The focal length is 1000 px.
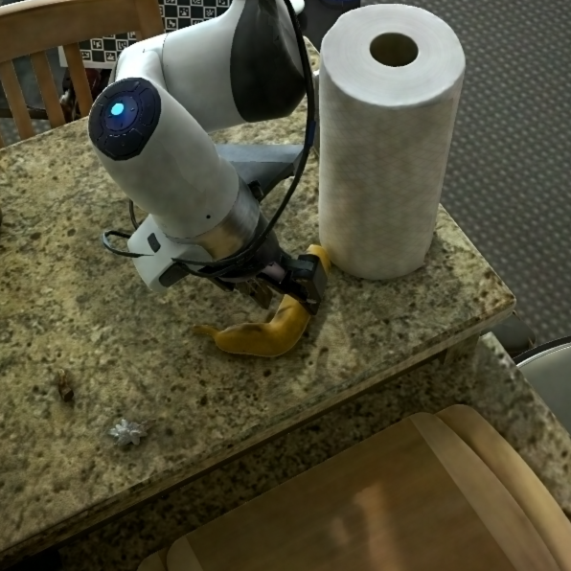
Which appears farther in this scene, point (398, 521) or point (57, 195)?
point (57, 195)

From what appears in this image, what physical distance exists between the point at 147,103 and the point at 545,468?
2.071 ft

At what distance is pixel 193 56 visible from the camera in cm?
85.1

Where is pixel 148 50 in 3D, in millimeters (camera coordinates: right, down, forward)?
(-120, -207, 874)

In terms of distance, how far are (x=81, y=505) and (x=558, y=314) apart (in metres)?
1.515

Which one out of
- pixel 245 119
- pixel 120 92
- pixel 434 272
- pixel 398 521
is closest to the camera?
pixel 120 92

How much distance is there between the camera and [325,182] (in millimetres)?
1054

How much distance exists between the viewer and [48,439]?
3.360ft

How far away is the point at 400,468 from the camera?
3.591 feet

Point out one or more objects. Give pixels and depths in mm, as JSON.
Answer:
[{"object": "wooden chair", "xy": [35, 24], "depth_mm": 1296}, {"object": "white paper towel roll", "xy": [374, 57], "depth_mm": 970}]

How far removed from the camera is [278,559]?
1.037 metres

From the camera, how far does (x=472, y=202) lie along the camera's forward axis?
7.976 feet

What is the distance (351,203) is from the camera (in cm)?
103.5

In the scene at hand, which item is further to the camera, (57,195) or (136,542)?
(57,195)

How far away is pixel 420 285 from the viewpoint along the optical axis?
1131 millimetres

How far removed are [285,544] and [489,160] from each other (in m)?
1.654

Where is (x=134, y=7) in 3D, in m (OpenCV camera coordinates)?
(-0.199, -0.368, 1.314)

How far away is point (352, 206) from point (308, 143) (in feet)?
0.646
